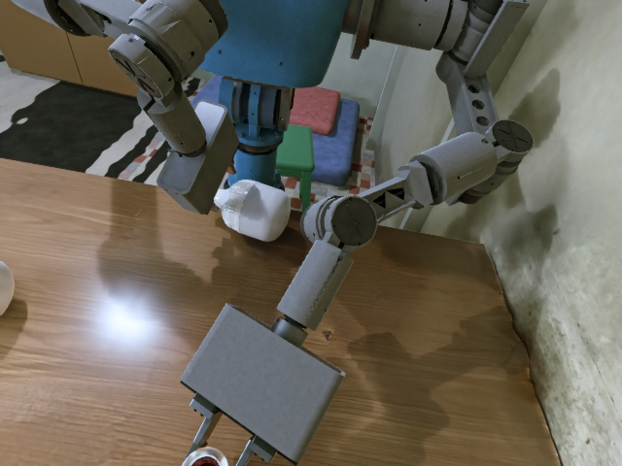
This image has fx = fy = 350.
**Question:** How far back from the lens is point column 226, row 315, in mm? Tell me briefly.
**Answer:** It's 350 mm away.

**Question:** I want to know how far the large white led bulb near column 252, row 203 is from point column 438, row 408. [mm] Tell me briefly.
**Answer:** They're about 407 mm apart.

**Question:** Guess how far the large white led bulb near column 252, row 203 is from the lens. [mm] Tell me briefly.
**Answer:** 574 mm, roughly.

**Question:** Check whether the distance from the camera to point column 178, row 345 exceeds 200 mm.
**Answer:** Yes

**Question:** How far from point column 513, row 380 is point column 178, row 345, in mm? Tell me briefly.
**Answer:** It comes to 495 mm.

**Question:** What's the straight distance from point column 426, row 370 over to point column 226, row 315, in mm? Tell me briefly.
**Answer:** Looks like 327 mm.

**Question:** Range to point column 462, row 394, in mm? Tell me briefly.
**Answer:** 501 mm from the camera.

